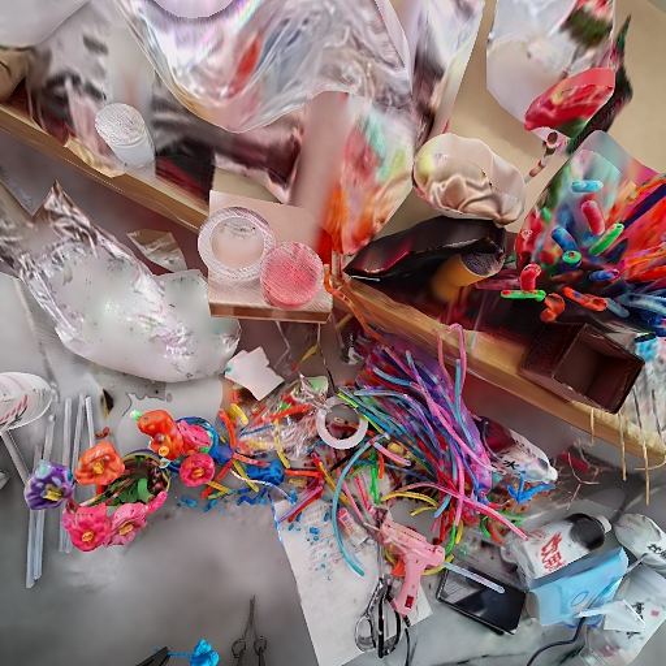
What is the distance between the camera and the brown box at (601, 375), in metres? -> 0.430
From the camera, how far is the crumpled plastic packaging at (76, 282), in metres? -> 0.389
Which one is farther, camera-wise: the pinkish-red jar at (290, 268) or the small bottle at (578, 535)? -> small bottle
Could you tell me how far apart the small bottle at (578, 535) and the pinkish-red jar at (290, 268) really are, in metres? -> 0.620
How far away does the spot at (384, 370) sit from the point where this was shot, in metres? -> 0.473
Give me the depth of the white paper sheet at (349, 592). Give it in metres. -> 0.485
